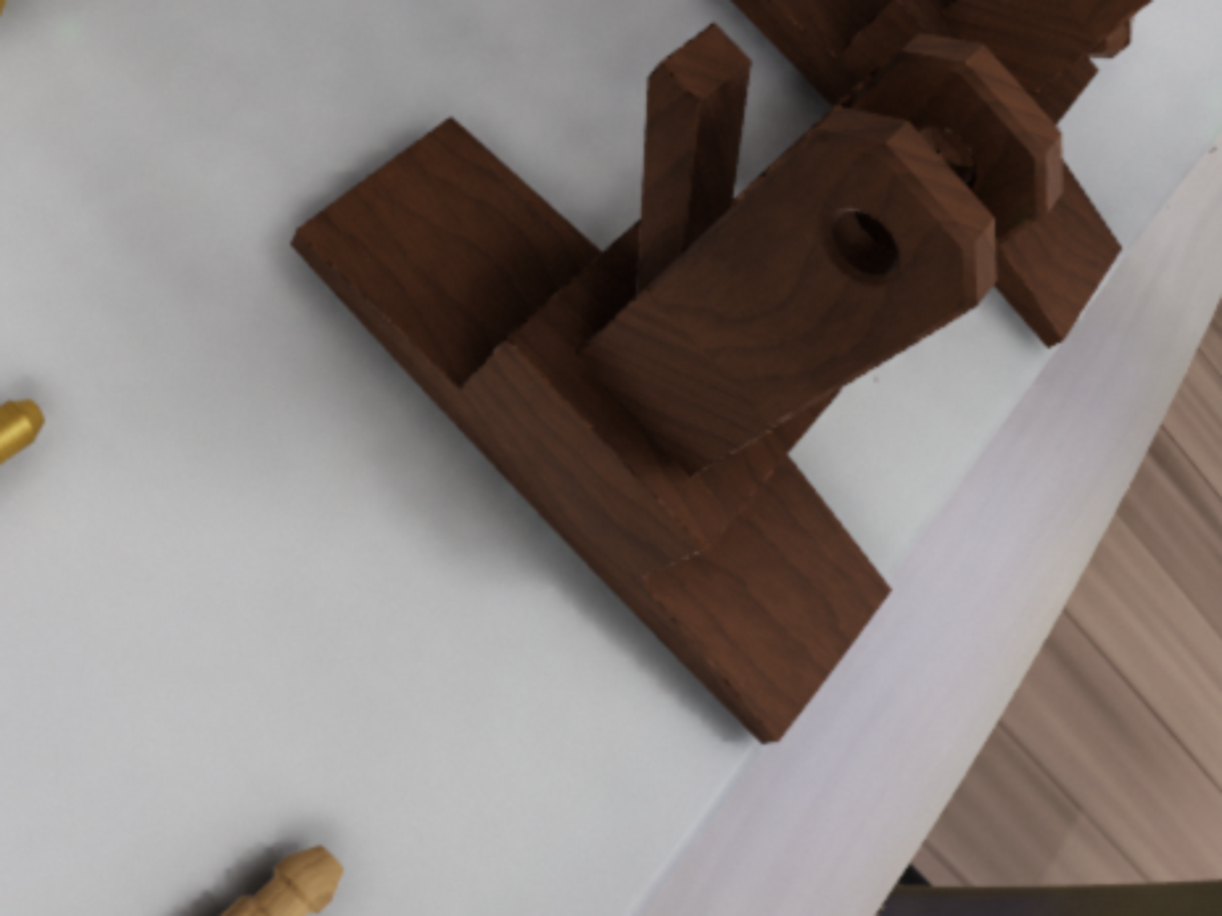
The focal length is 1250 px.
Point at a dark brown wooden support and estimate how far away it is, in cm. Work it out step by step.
Position in the image: (690, 376)
Edge pixels: (692, 37), (889, 359)
Size in pixels = sqrt((889 - 692)^2 + (359 - 37)^2) = 377 px
True size ≈ 4.7 cm
Depth = focal length * true size / size in pixels = 1250 * 4.7 / 377 = 15.6 cm
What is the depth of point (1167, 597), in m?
1.364
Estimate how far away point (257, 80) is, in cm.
22.8
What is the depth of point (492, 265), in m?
0.219
